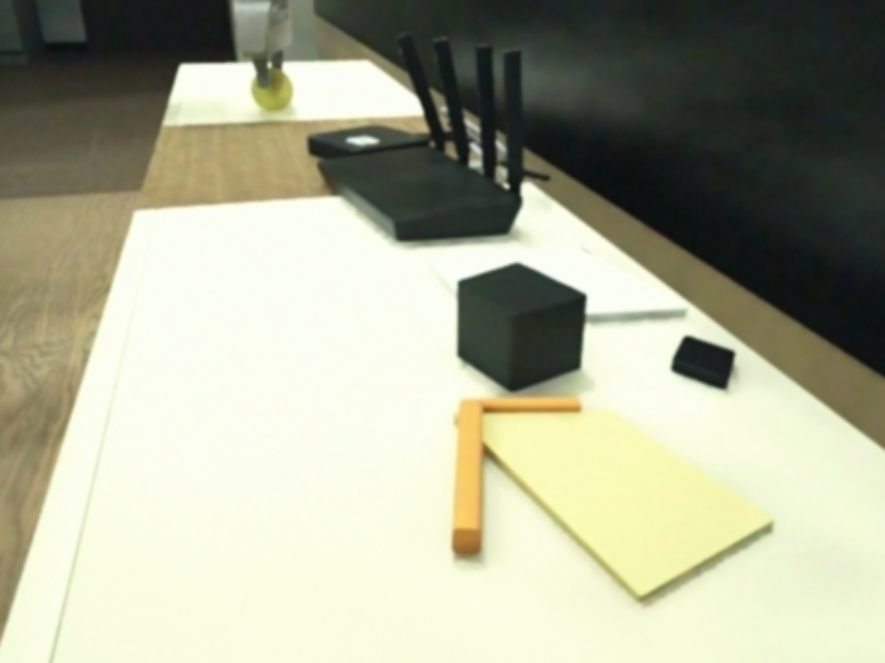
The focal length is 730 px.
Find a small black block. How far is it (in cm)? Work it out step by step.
Position in the image: (704, 357)
Edges: (675, 352), (732, 372)
Apparent size = √((732 − 675)² + (372 − 352)²) = 60 px
Actual size ≈ 3.4 cm
Depth = focal length × actual size / apparent size = 730 × 3.4 / 60 = 41.4 cm
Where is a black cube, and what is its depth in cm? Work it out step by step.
Position in the image: (497, 309)
Edges: (456, 327), (585, 327)
Apparent size = 585 − 456 = 129 px
Actual size ≈ 7.4 cm
Depth = focal length × actual size / apparent size = 730 × 7.4 / 129 = 41.9 cm
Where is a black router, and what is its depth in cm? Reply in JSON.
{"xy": [398, 206], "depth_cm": 62.2}
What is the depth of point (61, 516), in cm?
31.0
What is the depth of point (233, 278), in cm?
53.8
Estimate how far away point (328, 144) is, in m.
0.827
